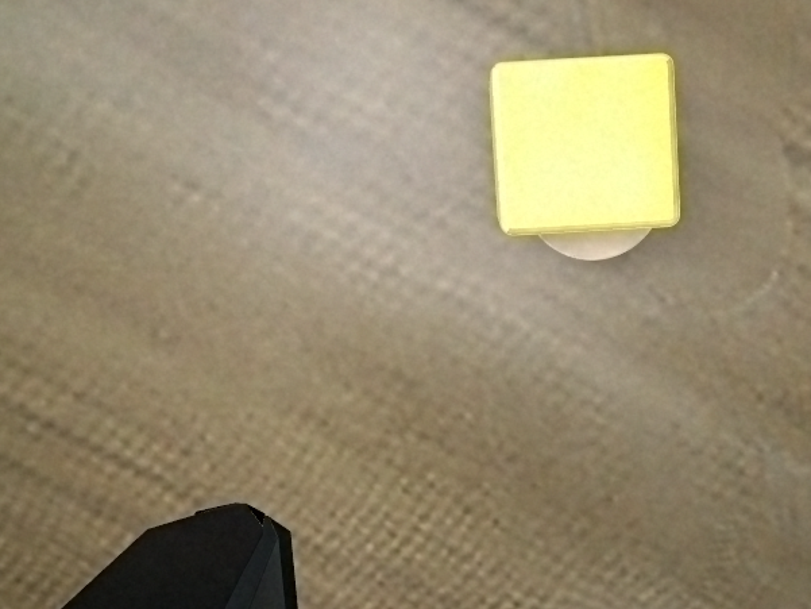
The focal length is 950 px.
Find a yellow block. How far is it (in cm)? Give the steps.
Position in the image: (606, 118)
Edges: (492, 149), (677, 139)
Size in the image = sqrt((677 - 492)^2 + (149 - 139)^2) = 185 px
Actual size ≈ 3.1 cm
Distance = focal length * actual size / size in the image = 950 * 3.1 / 185 = 15.9 cm
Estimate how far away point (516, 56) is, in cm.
21.3
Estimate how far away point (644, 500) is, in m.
0.225
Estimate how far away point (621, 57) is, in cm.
15.6
